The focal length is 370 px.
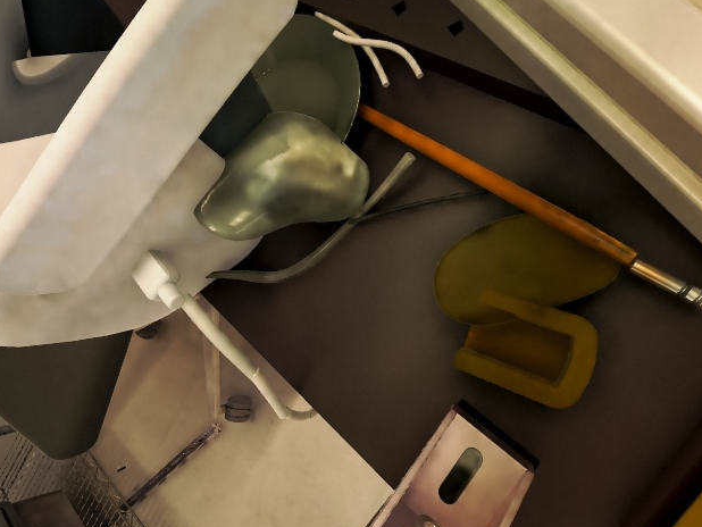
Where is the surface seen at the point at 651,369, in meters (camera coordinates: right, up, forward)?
(0.089, -0.031, 0.104)

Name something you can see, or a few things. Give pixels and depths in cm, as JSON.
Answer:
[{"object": "dark metal bar", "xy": [161, 474], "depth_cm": 113.7}, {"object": "orange thin rod", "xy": [603, 244], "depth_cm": 10.0}]

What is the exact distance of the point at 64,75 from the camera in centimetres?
12.9

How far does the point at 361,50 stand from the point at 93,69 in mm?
101

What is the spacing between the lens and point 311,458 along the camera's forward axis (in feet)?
3.169

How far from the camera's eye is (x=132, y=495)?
1.163m

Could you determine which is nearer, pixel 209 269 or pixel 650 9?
pixel 650 9

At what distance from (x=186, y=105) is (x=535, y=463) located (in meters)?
0.141

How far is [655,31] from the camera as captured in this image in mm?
69

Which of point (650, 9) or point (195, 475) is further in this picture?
point (195, 475)

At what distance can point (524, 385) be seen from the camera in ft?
0.355

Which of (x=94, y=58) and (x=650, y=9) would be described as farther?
(x=94, y=58)

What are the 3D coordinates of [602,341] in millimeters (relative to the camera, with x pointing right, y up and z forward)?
(79, -24, 110)

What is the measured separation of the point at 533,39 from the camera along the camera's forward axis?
10.2 cm

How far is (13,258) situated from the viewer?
0.095 metres

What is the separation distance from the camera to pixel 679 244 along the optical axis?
104 mm

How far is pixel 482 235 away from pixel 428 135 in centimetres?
5.0

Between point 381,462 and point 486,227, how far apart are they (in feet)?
0.301
